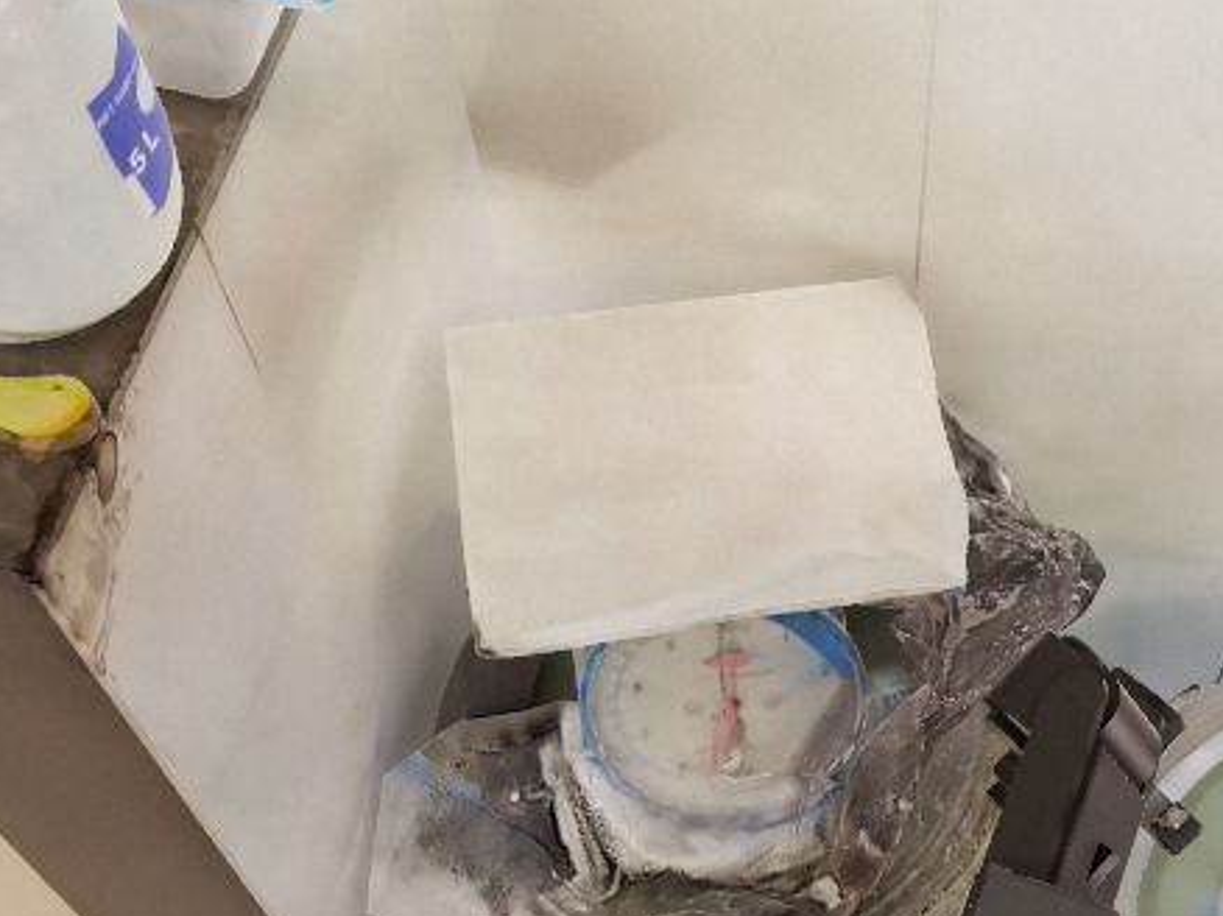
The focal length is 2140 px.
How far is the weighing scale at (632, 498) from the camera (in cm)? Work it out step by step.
True size ≈ 31.7 cm
Opposite edges: (466, 577), (968, 519)
Apparent size = √((968 - 466)² + (577 - 519)²) = 505 px
Distance = focal length × true size / apparent size = 2140 × 31.7 / 505 = 134.3 cm
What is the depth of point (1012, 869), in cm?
121.4
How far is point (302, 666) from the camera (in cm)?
136.2
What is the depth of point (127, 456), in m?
1.049
